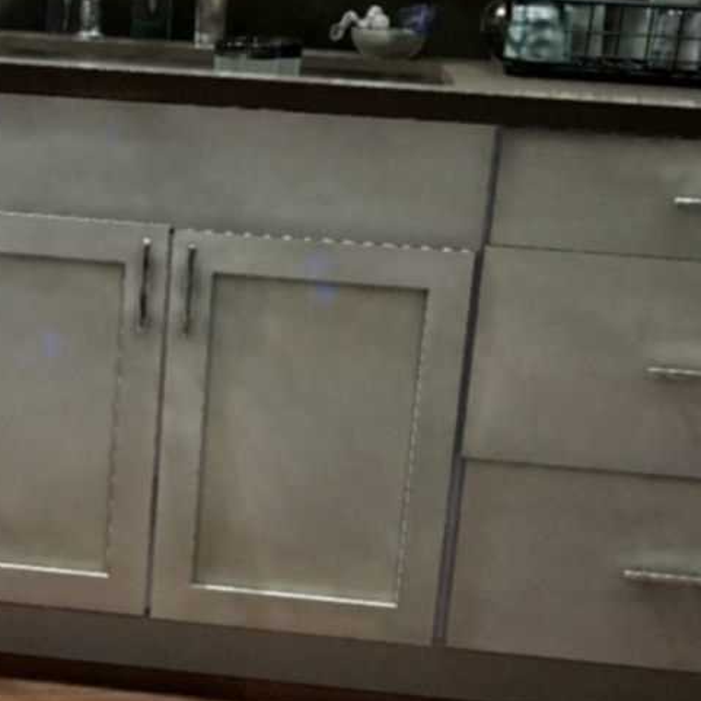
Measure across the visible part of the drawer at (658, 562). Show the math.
True span ≈ 28.6 cm
Endpoints: (648, 667), (667, 475)
Apparent span = sqrt((667 - 648)^2 + (667 - 475)^2) = 193 px
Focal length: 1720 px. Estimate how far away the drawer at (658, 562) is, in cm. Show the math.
Distance = focal length * true span / apparent span = 1720 * 28.6 / 193 = 254.9 cm
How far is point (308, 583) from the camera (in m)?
2.492
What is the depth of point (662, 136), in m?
2.278
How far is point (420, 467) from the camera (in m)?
2.415
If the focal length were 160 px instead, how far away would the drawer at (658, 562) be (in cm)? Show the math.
Distance = focal length * true span / apparent span = 160 * 28.6 / 193 = 23.7 cm
